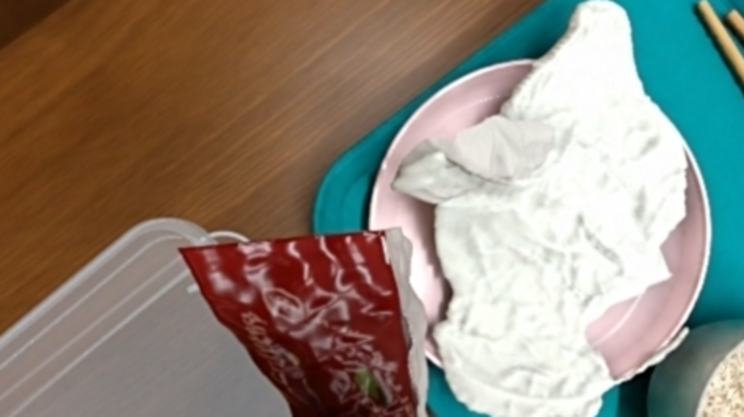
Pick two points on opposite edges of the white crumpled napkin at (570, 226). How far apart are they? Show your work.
Real size ≈ 13.5 cm
Edges: (441, 263), (684, 194)
Apparent size = √((684 − 441)² + (263 − 194)²) = 253 px
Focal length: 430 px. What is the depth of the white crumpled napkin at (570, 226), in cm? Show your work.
Distance from the camera = focal length × real size ÷ apparent size = 430 × 13.5 ÷ 253 = 22.9 cm
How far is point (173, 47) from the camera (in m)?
0.265
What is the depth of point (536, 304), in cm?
23.1
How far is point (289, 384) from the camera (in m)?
0.087
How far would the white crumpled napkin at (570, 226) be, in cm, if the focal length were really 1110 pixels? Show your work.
Distance from the camera = focal length × real size ÷ apparent size = 1110 × 13.5 ÷ 253 = 59.2 cm
